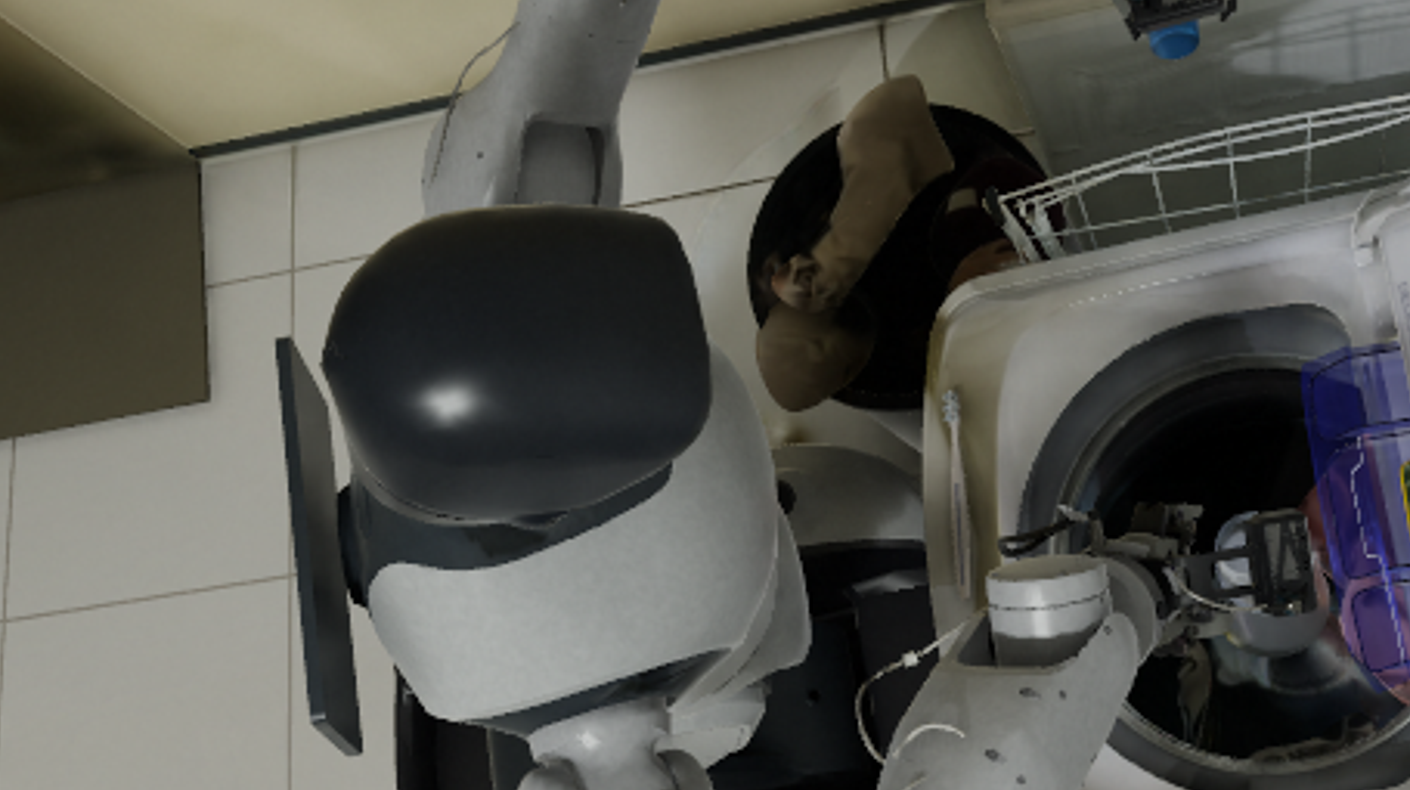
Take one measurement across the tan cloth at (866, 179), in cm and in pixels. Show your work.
Physical size ≈ 27.8 cm
Endpoints: (774, 290), (929, 104)
Size in pixels = √((929 − 774)² + (290 − 104)²) = 242 px
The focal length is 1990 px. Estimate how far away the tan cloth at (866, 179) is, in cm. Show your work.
Distance from the camera = focal length × physical size / size in pixels = 1990 × 27.8 / 242 = 228.6 cm
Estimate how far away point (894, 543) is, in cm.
228.5
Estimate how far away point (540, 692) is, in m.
1.270
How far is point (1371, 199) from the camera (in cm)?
163.8
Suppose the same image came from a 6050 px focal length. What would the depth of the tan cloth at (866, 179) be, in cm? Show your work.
Distance from the camera = focal length × physical size / size in pixels = 6050 × 27.8 / 242 = 695.0 cm
